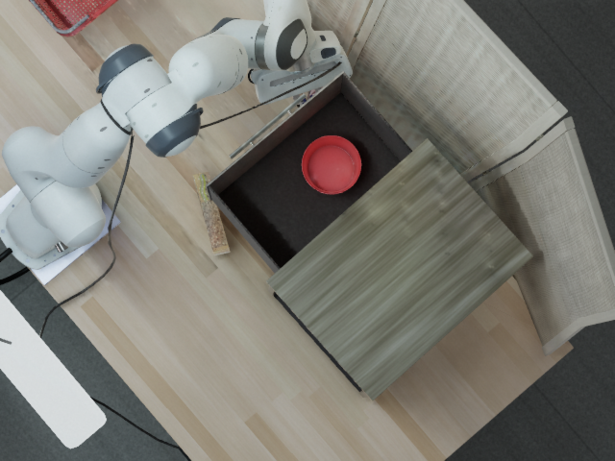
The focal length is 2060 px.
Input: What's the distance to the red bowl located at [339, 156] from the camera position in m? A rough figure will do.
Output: 4.1 meters.
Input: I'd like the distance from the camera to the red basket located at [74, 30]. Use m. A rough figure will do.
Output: 4.2 meters.
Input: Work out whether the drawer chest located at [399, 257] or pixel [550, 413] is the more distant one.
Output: Pixel [550, 413].
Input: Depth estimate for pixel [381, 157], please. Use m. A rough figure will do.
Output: 4.1 meters.
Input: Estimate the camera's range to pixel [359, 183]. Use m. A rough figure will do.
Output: 4.1 meters.
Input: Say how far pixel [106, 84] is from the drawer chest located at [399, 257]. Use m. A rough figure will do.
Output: 0.6 meters.
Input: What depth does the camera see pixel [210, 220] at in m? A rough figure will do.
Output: 4.2 meters.
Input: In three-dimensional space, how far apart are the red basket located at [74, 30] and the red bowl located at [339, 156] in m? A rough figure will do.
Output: 0.6 meters.
